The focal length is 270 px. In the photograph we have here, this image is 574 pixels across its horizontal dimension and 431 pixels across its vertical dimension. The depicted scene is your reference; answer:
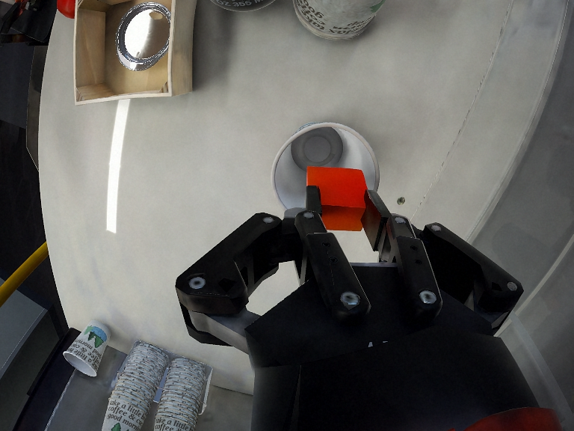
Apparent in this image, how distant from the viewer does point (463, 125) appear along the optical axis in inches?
11.49

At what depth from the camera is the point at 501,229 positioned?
0.214 m

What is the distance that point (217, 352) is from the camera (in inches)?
20.35

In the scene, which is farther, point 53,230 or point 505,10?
point 53,230

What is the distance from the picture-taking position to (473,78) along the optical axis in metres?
0.262

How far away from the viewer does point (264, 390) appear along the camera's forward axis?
5.5cm

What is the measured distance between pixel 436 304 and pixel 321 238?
4.8cm

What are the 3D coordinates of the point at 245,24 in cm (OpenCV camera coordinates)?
(-4.6, -21.1, 25.1)

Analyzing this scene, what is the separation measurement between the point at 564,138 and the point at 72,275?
782 millimetres

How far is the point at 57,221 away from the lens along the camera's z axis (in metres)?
0.379

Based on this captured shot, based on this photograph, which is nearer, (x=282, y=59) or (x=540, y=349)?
(x=540, y=349)

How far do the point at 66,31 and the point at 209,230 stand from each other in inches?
14.68

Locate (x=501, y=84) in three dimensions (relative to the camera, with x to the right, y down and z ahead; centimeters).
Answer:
(25.8, -15.7, 23.2)

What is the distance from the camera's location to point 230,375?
0.564 m

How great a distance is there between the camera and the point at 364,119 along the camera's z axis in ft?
0.982

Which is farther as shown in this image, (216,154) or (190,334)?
(216,154)

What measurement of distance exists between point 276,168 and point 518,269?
23.3cm
